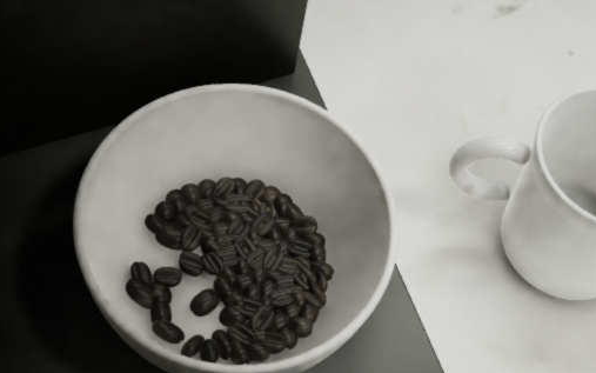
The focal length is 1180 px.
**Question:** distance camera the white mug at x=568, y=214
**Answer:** 50.3 centimeters

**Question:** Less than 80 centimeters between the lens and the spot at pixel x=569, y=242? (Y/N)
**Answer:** Y

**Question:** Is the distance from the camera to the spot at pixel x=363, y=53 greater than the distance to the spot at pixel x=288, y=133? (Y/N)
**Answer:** Y

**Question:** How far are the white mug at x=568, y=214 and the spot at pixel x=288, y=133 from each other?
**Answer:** 12.6 centimeters

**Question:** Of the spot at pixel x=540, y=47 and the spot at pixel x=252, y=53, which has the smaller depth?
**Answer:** The spot at pixel x=252, y=53

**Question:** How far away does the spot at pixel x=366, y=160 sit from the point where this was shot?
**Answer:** 44.3 centimeters

